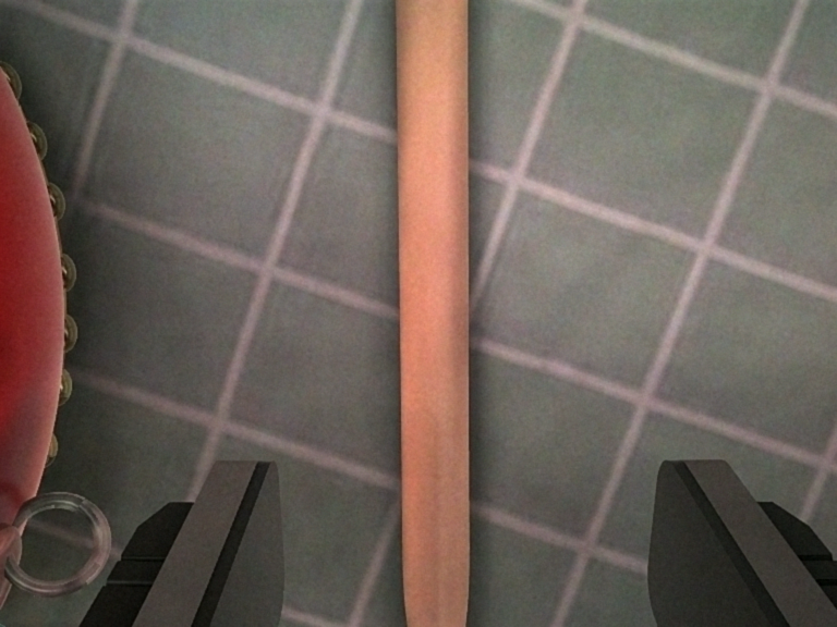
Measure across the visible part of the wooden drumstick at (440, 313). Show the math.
Physical span ≈ 1.5 cm
Endpoints: (400, 313), (468, 313)
Span in the image = 468 - 400 = 68 px
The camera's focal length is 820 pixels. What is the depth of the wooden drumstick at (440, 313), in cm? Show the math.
Distance from the camera = focal length · physical span / span in the image = 820 · 1.5 / 68 = 18.1 cm
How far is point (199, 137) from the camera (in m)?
0.185
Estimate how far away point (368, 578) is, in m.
0.195
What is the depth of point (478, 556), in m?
0.196
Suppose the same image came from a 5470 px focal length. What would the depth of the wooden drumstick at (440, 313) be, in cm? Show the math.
Distance from the camera = focal length · physical span / span in the image = 5470 · 1.5 / 68 = 120.7 cm
